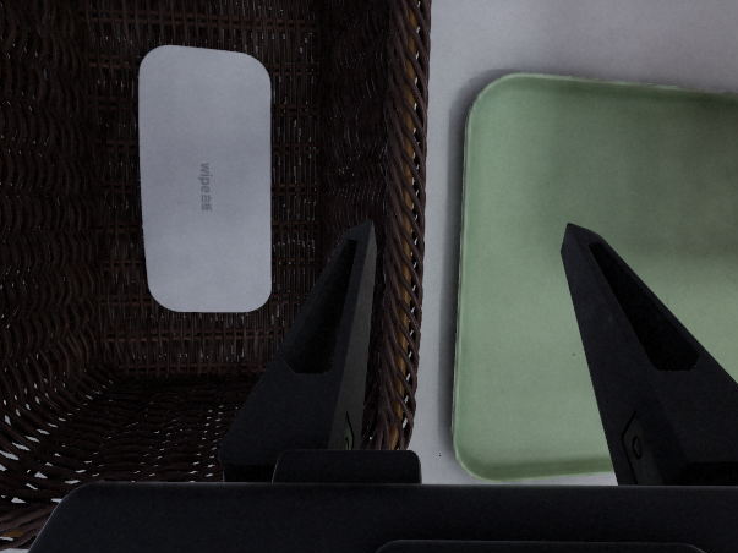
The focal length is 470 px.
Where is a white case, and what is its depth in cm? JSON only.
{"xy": [205, 92], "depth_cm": 22.4}
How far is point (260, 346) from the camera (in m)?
0.276
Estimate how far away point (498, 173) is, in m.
0.297
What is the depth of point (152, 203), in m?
0.226
